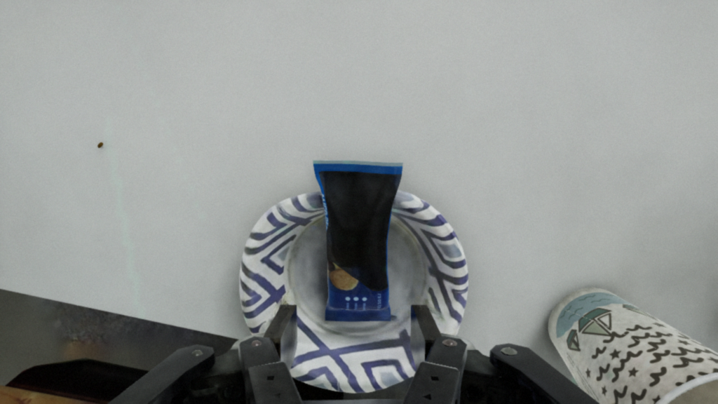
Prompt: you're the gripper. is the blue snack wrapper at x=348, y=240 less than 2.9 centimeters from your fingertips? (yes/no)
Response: no

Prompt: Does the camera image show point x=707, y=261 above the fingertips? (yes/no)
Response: Yes.

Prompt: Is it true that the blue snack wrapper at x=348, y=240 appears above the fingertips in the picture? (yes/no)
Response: Yes.

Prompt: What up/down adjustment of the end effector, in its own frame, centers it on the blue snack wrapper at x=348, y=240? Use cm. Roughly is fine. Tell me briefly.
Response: The gripper should go 3 centimeters up.

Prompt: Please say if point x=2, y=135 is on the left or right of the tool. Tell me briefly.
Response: Left, judging by the image.

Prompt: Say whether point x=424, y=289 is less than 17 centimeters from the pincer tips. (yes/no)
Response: yes

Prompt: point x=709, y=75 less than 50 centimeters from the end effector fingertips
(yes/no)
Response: yes

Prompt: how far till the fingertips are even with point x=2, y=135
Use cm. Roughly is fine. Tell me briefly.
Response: 9 centimeters more.

